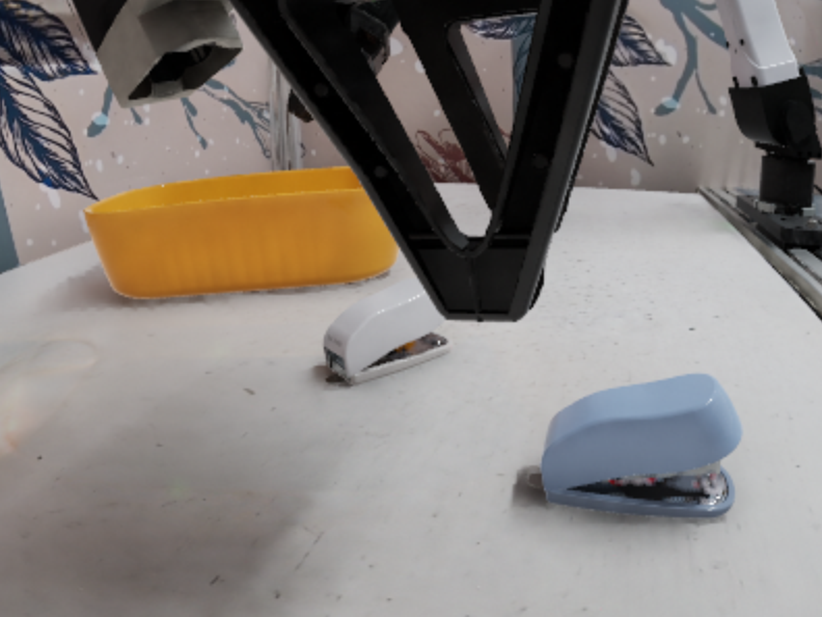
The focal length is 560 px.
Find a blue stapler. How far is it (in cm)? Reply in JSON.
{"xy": [683, 431], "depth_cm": 14.0}
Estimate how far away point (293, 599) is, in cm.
12.3
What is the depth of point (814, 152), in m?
0.464
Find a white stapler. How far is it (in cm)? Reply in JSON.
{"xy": [397, 312], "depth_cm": 24.3}
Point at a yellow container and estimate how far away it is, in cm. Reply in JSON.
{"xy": [189, 235], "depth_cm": 33.0}
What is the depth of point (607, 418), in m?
0.148
